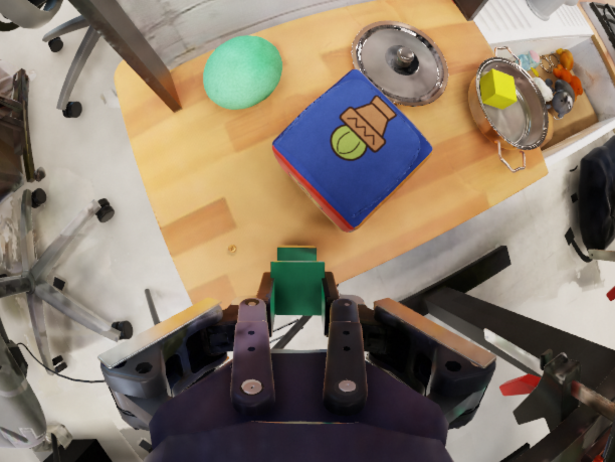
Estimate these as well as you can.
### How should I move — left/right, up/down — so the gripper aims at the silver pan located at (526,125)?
Right: 25.2 cm, up: 12.8 cm

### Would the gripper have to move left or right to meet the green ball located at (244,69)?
Left

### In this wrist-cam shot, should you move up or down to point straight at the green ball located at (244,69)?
Up

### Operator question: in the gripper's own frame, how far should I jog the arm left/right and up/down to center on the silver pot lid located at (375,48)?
Right: 7.5 cm, up: 18.5 cm

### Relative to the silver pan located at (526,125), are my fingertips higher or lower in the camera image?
Lower

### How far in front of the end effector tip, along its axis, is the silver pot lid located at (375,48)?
12.1 cm

